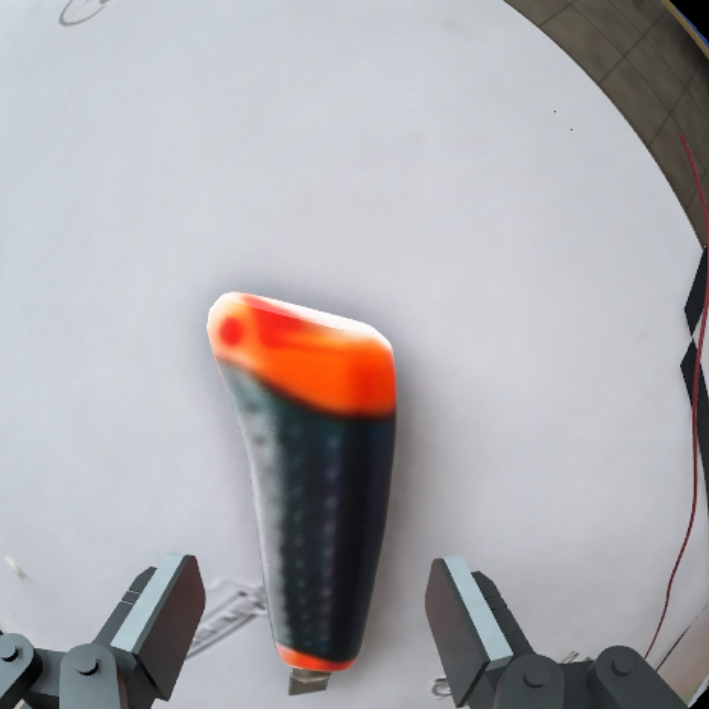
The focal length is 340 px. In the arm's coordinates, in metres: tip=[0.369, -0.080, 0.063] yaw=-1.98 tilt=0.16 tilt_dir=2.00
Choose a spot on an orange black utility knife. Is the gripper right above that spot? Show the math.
Orange black utility knife: pixel (325, 529)
Going straight down, the gripper lands at: (316, 573)
Offset right in the image ≈ 0.003 m
Offset up in the image ≈ 0.016 m
Image right, in the arm's axes = (cos(yaw), sin(yaw)) = (cos(-1.98), sin(-1.98)) = (-0.398, -0.917)
Image up, in the arm's axes = (-sin(yaw), cos(yaw)) = (0.917, -0.398)
Move = offset right × image right + offset up × image up = 0.003 × (-0.398, -0.917) + 0.016 × (0.917, -0.398) = (0.013, -0.009) m
New position = tip + move = (0.369, -0.080) + (0.013, -0.009) = (0.382, -0.089) m
Distance to move = √(0.013² + (-0.009)²) = 0.016 m
Lined up (within 0.02 m)? 0.016 < 0.02, so yes
